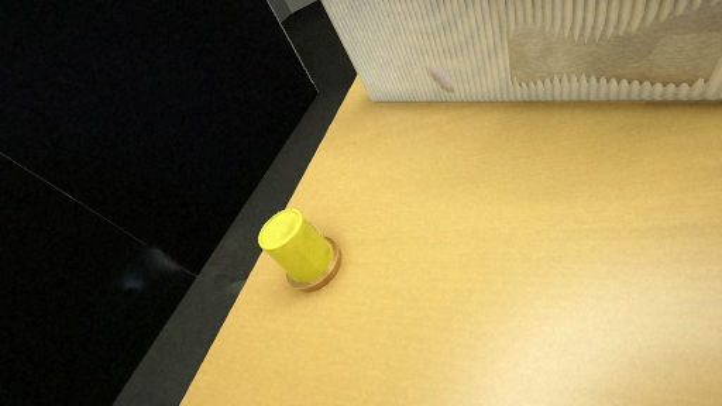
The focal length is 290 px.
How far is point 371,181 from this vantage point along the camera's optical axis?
0.30m

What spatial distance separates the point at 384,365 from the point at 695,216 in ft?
0.64

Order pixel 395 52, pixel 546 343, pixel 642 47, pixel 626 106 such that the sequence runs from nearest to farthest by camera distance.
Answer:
1. pixel 546 343
2. pixel 642 47
3. pixel 626 106
4. pixel 395 52

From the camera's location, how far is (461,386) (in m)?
0.15

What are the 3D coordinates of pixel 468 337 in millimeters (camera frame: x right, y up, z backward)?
(62, -78, -166)

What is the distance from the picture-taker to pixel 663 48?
0.19 metres

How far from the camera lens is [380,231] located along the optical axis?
25.0 centimetres

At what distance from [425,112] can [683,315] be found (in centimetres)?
28.3

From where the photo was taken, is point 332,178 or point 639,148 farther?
point 332,178

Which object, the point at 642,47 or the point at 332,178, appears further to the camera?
the point at 332,178

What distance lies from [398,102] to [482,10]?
16.3 centimetres

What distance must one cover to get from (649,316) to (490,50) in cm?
23.3

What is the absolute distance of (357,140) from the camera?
37.6 centimetres

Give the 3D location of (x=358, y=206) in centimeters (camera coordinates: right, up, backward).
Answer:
(-0.2, -0.4, -28.4)

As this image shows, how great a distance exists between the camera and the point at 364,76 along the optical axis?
1.297 ft

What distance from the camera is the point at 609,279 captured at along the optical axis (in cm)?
15.6

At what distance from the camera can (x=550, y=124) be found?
252 mm
